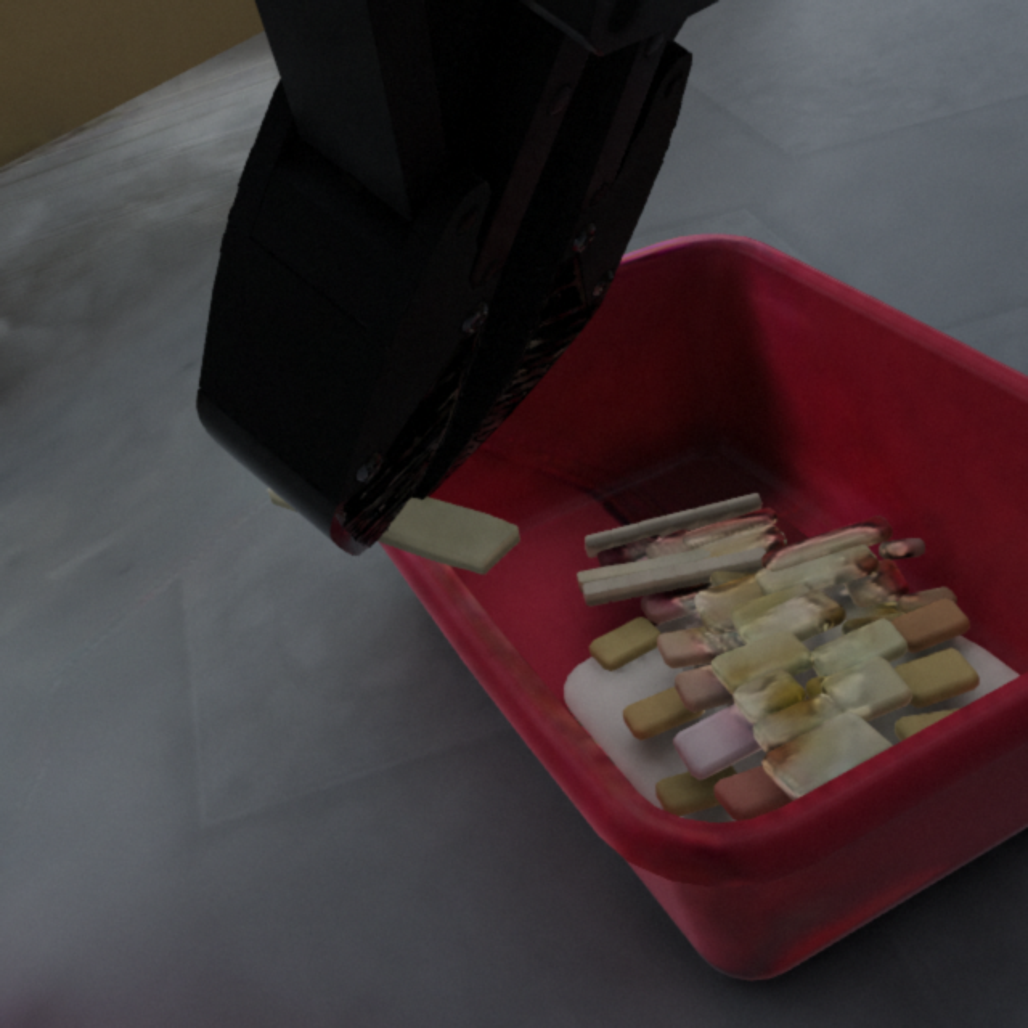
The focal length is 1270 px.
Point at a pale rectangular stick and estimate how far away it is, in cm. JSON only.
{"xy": [587, 574], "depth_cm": 31.0}
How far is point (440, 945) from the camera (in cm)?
25.2
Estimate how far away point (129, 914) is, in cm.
27.0
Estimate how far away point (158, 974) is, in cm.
25.6
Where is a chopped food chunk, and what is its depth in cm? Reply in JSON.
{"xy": [885, 691], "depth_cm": 24.3}
